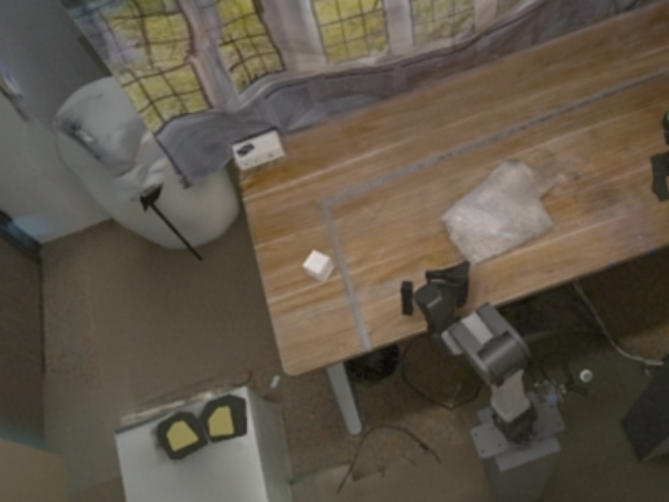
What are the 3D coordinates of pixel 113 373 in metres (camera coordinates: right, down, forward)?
(-0.917, 0.511, 2.713)

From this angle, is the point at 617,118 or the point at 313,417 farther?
the point at 313,417

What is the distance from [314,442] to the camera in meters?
2.384

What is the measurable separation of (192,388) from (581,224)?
1.675 meters

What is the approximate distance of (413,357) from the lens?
2450 mm

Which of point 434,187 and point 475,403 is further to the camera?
point 475,403

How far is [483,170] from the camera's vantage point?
1.744 meters

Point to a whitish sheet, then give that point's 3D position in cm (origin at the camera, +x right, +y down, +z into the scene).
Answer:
(507,198), at (45.2, -13.6, 165.8)

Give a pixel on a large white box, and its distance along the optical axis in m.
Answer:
(192,468), 2.121 m

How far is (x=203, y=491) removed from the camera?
2.076m

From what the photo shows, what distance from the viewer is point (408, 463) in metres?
2.270

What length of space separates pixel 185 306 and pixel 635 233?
1.869 metres

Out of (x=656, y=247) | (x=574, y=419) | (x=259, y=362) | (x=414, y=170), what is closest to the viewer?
(x=656, y=247)

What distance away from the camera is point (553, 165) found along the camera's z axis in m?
1.702

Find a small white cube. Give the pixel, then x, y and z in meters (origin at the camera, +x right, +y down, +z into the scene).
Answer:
(318,270), at (-0.041, 0.051, 1.654)

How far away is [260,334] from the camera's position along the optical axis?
2.643 meters

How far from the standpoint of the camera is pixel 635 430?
2023 millimetres

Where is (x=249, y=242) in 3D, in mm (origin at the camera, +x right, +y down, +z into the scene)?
(-374, -35, 2866)

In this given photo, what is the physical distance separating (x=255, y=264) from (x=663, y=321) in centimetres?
163.8

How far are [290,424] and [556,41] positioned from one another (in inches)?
63.72
